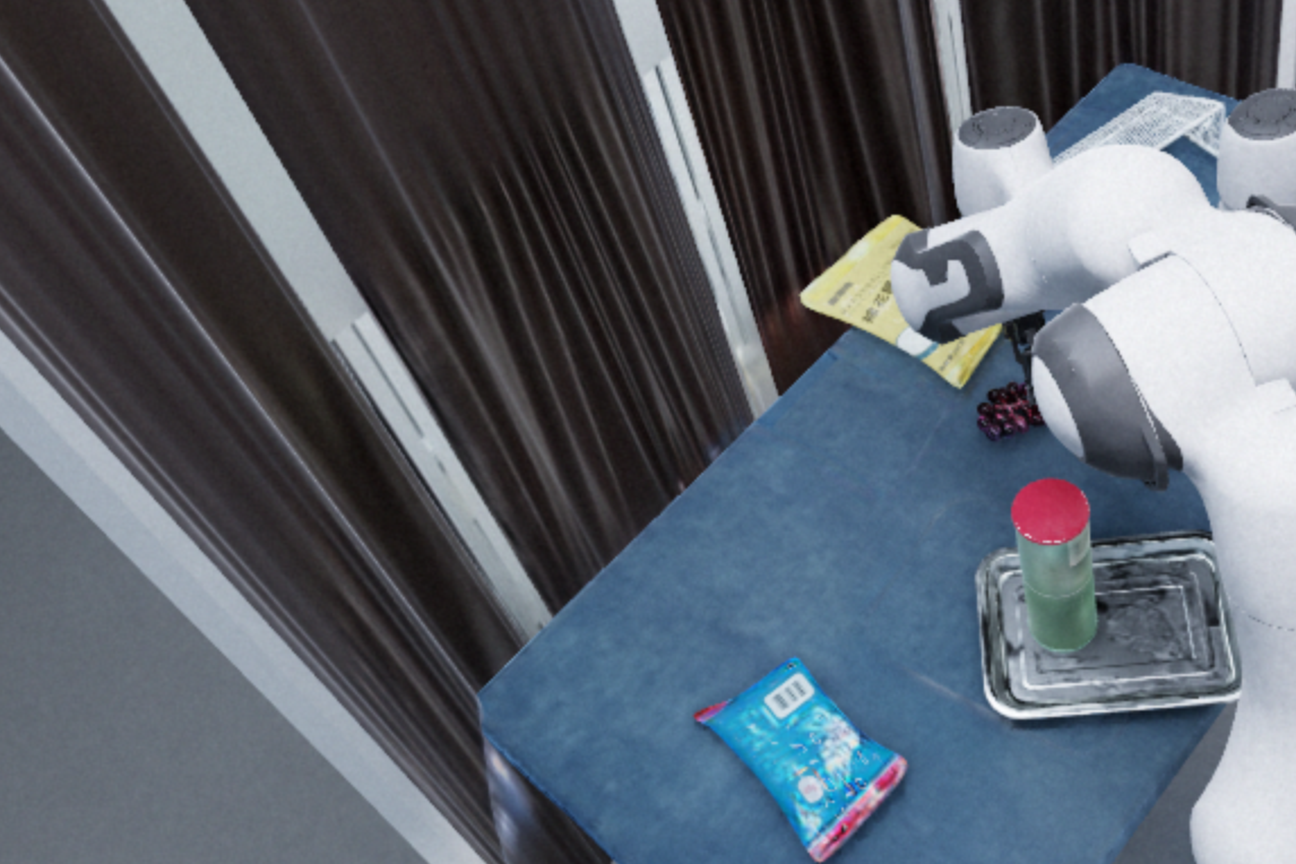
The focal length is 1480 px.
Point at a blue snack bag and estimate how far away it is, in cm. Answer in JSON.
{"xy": [795, 722], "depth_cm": 140.9}
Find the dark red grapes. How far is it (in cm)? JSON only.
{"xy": [1007, 415], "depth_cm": 160.4}
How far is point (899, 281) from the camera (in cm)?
125.4
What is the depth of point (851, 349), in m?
1.744
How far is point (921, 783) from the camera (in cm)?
138.3
